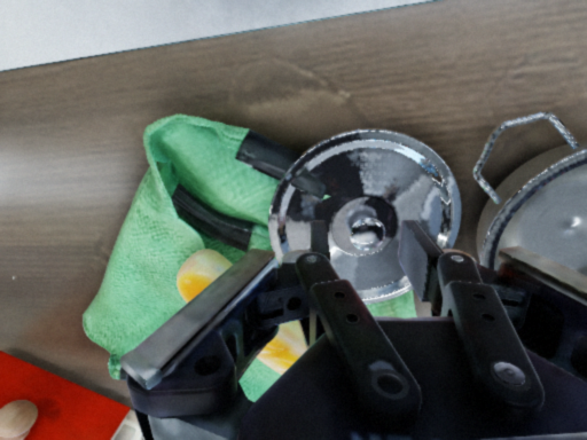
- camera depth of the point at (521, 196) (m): 0.141
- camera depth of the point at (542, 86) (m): 0.151
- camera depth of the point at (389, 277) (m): 0.192
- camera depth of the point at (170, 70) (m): 0.174
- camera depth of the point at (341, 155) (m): 0.164
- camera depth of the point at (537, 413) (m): 0.065
